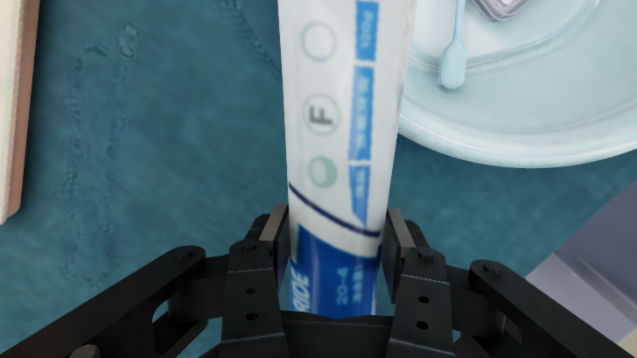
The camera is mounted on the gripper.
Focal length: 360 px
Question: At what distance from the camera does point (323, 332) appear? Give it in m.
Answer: 0.083 m.

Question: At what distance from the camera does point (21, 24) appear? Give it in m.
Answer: 0.253 m.

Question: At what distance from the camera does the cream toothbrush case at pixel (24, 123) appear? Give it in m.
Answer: 0.288 m.

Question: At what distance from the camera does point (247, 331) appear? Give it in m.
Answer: 0.075 m.

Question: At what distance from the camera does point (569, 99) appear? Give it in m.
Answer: 0.214 m.

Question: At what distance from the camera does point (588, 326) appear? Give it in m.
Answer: 0.085 m.

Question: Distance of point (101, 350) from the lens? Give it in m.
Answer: 0.082 m.

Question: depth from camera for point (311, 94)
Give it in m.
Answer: 0.127 m.

